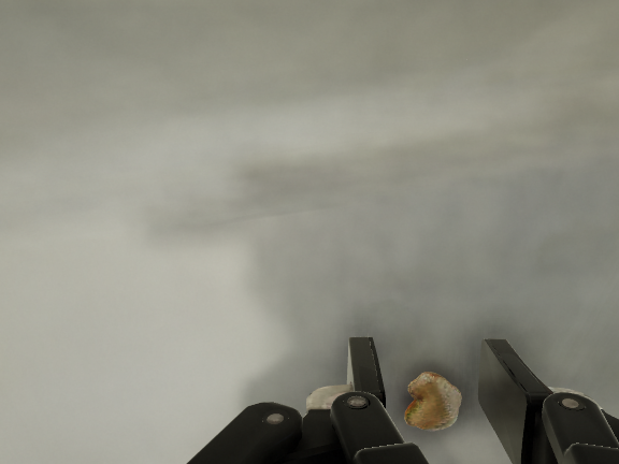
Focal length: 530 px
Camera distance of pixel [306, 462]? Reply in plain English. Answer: The camera sees pixel [306, 462] at a depth of 4.3 inches.
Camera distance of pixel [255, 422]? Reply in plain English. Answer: The camera sees pixel [255, 422] at a depth of 4.4 inches.
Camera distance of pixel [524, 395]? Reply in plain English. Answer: The camera sees pixel [524, 395] at a depth of 4.9 inches.
